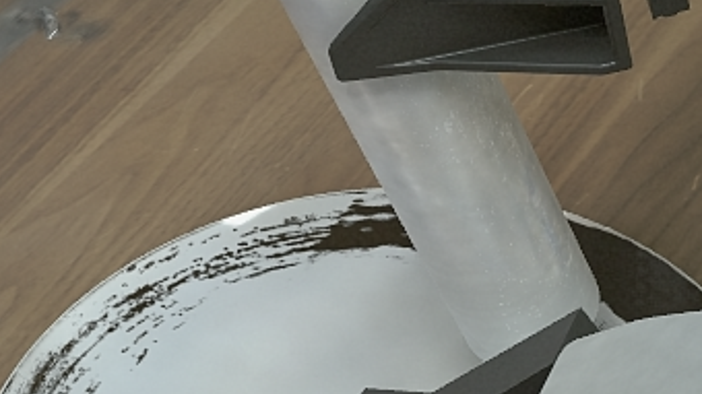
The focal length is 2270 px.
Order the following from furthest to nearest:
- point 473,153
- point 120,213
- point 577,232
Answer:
point 120,213 > point 577,232 > point 473,153

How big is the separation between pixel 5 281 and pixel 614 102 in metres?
0.244

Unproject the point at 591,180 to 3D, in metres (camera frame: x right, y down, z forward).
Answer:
(0.090, -0.006, 0.847)

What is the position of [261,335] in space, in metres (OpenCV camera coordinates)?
(-0.031, 0.048, 0.795)

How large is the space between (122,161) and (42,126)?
0.142 feet

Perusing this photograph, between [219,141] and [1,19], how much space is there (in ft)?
0.447

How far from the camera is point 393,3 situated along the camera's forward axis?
59.8 cm

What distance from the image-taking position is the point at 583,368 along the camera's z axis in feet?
1.001

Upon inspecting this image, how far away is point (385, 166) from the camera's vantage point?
65.5 cm

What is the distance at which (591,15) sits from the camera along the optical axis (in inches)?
23.79

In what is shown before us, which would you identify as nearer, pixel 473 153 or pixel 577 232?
pixel 473 153

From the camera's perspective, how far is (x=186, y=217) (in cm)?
85.2

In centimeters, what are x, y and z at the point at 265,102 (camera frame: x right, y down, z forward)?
(-3.4, -3.8, 90.3)

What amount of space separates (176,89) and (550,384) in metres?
0.618

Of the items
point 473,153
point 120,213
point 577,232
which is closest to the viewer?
point 473,153

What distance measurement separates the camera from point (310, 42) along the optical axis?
2.045 feet

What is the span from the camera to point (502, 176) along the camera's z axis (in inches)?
25.99

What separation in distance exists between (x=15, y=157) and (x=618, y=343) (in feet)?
2.003

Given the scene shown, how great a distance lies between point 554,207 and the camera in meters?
0.688

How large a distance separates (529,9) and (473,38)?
1.7 centimetres

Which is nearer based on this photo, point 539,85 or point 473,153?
point 473,153

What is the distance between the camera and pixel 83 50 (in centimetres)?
94.1
